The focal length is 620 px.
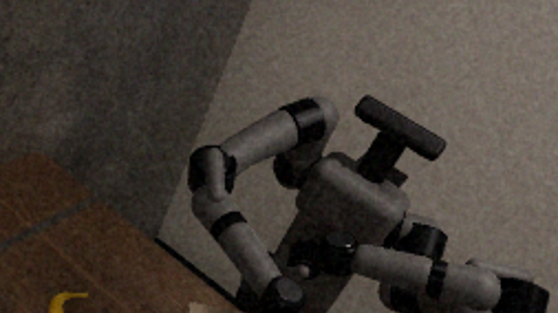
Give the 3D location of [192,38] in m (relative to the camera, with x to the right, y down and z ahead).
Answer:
(-0.273, -0.367, 1.957)

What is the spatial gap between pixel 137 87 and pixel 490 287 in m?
1.190

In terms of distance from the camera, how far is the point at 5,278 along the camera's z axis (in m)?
1.179

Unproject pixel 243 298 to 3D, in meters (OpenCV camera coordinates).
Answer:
(-0.065, 0.260, 1.118)

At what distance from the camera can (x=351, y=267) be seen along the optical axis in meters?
1.061

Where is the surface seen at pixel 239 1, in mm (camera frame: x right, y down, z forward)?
(-137, -506, 2085)

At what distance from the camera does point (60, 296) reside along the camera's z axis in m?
1.177

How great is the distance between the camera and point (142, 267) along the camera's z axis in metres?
1.375

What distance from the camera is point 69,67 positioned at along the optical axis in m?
1.497

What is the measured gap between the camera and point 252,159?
3.833 feet

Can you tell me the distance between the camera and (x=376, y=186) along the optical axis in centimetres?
127.0

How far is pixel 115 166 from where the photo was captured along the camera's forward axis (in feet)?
6.520

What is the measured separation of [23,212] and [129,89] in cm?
56.8

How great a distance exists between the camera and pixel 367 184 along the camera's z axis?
4.141 feet
